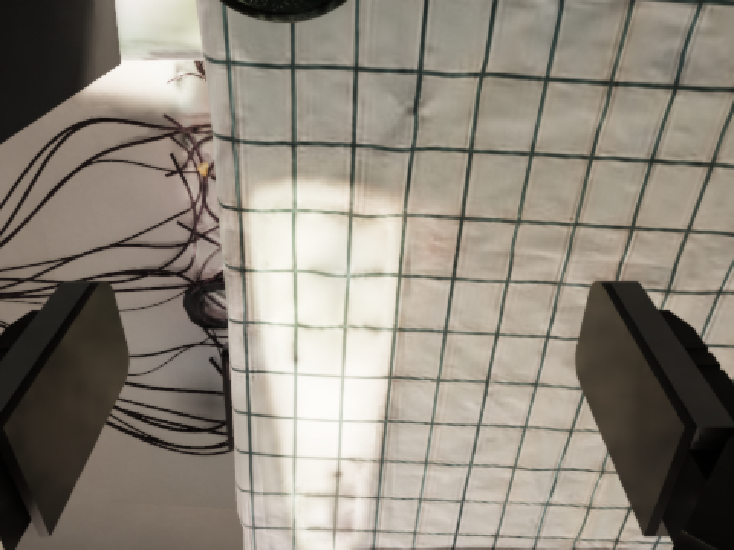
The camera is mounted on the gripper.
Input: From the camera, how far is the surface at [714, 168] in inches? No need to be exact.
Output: About 16 inches.
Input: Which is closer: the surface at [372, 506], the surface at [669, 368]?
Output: The surface at [669, 368].
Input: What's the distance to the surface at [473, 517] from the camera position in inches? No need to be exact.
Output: About 23 inches.
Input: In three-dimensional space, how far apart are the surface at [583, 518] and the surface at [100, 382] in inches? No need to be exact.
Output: About 23 inches.
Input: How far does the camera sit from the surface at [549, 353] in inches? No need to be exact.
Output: About 19 inches.
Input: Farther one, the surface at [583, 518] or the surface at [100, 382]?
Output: The surface at [583, 518].
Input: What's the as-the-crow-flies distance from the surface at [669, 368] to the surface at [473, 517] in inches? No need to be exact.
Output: About 21 inches.
